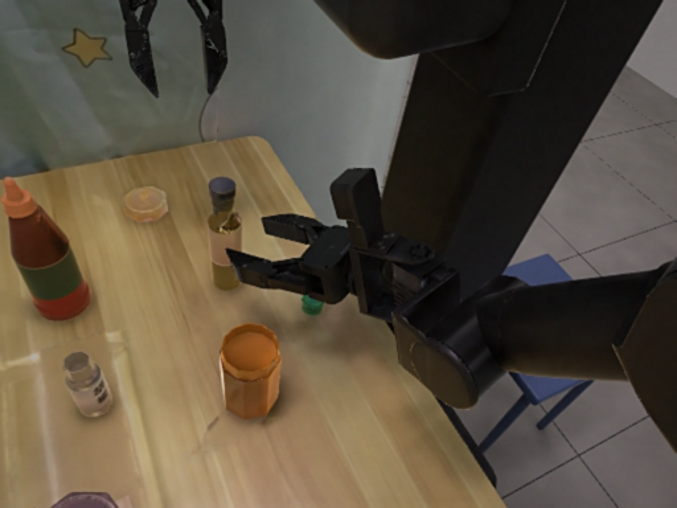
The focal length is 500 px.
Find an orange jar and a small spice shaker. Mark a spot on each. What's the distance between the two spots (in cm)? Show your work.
Orange jar: pixel (255, 345), depth: about 58.0 cm
Small spice shaker: pixel (85, 384), depth: about 54.5 cm
Offset across the image: about 18.2 cm
Depth offset = 58.0 - 54.5 = 3.5 cm
Total distance = sqrt(offset across the image^2 + depth offset^2) = sqrt(18.2^2 + 3.5^2) = 18.5 cm
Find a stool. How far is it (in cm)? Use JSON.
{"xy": [532, 384], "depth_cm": 104.4}
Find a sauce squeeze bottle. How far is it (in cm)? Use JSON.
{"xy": [53, 273], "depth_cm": 61.1}
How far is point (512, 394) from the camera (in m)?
1.536
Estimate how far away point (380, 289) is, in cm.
60.2
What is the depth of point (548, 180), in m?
0.651
